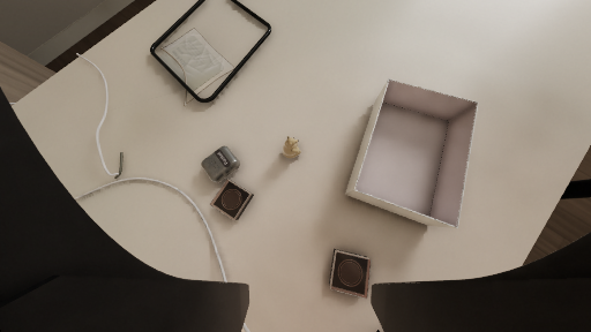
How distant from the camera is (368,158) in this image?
0.841ft

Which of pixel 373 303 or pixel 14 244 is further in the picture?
pixel 373 303

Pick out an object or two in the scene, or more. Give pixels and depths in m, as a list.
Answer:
- white bin (427,129): 0.263 m
- grey case (227,159): 0.250 m
- beige bear figurine (292,143): 0.229 m

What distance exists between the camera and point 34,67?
88.7 cm

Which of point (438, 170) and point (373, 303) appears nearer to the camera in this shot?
point (373, 303)

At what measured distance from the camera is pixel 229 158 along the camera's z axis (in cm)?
25.0

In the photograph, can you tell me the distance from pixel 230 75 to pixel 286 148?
0.589ft

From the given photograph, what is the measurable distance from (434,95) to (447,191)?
0.424 ft

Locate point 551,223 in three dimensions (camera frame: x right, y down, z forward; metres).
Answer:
(1.289, 0.288, 0.874)

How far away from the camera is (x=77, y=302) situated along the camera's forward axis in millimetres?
22

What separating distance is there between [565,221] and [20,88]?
2.471 metres

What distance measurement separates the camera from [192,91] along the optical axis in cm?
29.6

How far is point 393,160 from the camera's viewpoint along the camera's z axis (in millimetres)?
253

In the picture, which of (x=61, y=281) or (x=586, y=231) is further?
(x=586, y=231)

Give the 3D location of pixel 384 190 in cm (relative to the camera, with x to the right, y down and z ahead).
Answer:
(12.5, 3.5, 24.3)

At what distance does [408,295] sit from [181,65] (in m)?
0.437

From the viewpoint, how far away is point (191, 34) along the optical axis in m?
0.347

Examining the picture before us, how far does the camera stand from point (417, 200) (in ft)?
0.778
